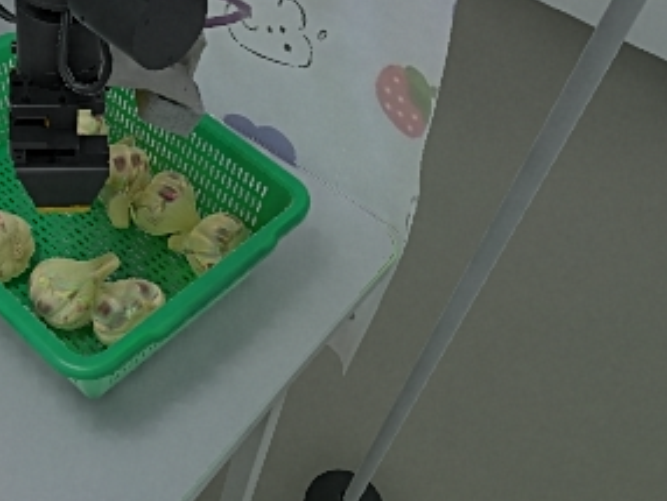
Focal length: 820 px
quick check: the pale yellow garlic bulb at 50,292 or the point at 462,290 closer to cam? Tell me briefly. the pale yellow garlic bulb at 50,292
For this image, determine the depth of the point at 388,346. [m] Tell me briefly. I'd say 1.680 m.
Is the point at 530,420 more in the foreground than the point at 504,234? no
